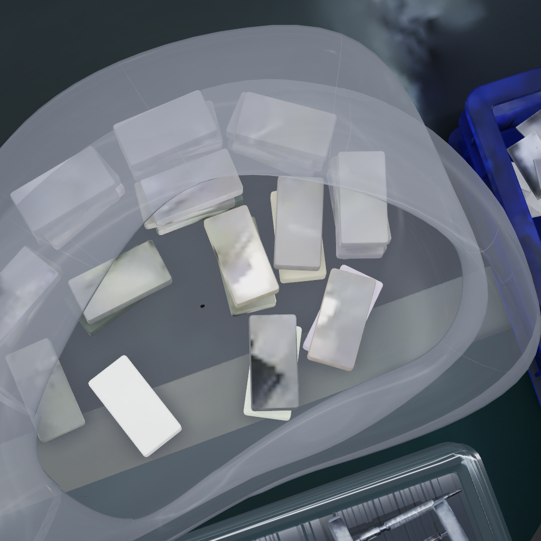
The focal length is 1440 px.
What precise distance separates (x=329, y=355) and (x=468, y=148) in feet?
0.506

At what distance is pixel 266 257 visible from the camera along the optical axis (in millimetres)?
897

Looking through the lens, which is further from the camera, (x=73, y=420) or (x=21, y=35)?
(x=21, y=35)

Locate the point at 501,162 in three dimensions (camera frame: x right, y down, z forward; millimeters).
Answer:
(137, -64, 852)

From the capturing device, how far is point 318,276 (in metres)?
0.909

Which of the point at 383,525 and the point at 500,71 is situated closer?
the point at 383,525

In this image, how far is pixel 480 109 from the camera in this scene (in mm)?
858

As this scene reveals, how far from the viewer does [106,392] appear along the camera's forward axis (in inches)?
35.02

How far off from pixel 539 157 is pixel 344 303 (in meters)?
0.149

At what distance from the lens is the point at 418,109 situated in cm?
95.1

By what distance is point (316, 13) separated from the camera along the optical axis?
37.93 inches

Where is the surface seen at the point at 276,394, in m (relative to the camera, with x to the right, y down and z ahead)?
(0.003, 0.076, 0.879)

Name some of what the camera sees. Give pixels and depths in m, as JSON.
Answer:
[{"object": "rectangular block", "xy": [295, 212], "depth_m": 0.903}, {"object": "white block", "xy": [128, 398], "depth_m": 0.889}]

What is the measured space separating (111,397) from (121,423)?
0.018 meters

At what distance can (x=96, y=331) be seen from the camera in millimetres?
903

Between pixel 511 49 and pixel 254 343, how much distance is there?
269 mm

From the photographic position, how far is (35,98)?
946mm

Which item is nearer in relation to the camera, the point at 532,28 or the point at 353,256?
the point at 353,256
